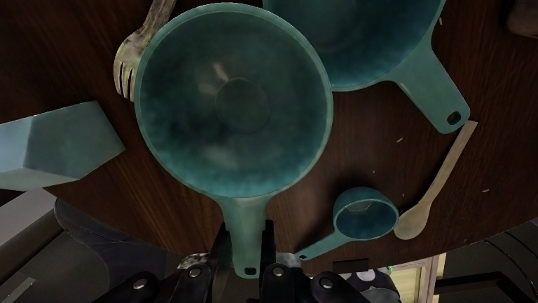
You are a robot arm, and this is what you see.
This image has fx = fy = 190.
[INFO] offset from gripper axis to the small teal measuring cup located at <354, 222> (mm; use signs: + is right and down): [112, 49]
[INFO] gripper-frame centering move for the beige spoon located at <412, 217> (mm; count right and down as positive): [184, 46]
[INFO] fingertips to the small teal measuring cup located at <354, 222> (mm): 153
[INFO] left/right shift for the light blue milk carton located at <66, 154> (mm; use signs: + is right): -135
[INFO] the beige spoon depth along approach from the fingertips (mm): 100
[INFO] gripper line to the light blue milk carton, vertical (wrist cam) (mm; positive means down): -46
